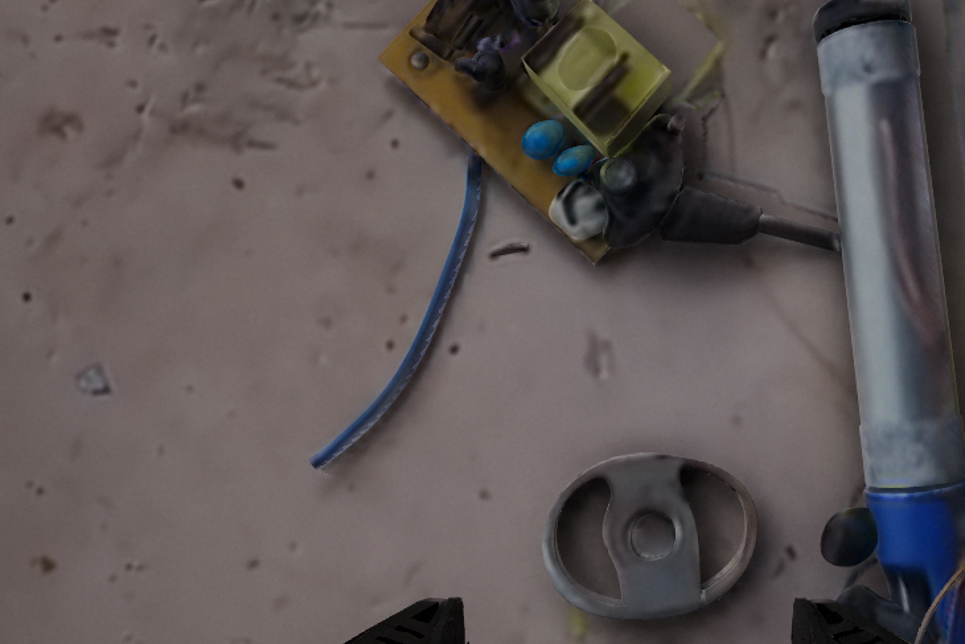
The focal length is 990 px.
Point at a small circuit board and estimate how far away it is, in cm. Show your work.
Pixel: (570, 80)
Edges: (540, 214), (671, 76)
Size in pixels = √((671 - 540)² + (214 - 76)²) = 190 px
Physical size ≈ 3.6 cm
Depth = focal length · physical size / size in pixels = 990 · 3.6 / 190 = 18.8 cm
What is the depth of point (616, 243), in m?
0.19
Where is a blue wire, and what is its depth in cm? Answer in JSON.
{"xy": [423, 341], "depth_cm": 18.8}
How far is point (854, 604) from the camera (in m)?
0.17
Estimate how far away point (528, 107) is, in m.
0.19
